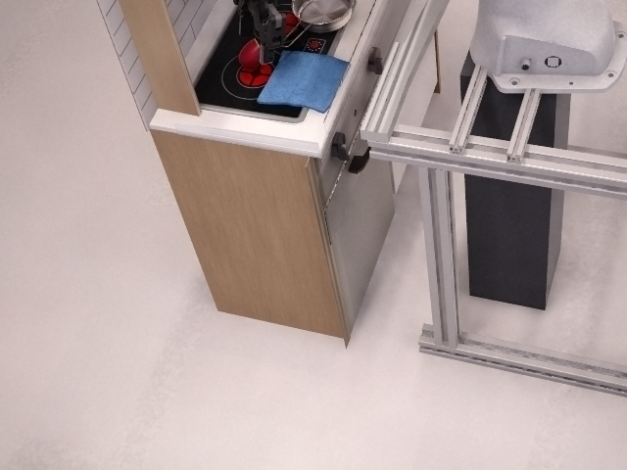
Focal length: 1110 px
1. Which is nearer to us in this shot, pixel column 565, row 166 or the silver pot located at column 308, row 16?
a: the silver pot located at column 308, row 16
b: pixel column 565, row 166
b
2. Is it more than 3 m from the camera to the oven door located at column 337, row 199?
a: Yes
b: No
b
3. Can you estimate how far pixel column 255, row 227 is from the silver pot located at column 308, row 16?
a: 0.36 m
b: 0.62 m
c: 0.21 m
a
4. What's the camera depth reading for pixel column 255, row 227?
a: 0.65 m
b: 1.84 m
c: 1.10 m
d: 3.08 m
b
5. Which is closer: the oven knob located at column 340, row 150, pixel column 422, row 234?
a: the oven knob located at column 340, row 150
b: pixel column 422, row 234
a
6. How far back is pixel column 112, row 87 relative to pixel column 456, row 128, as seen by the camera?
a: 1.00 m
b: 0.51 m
a
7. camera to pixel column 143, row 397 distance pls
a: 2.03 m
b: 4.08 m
a
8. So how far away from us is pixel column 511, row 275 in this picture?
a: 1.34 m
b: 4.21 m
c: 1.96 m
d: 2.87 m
c
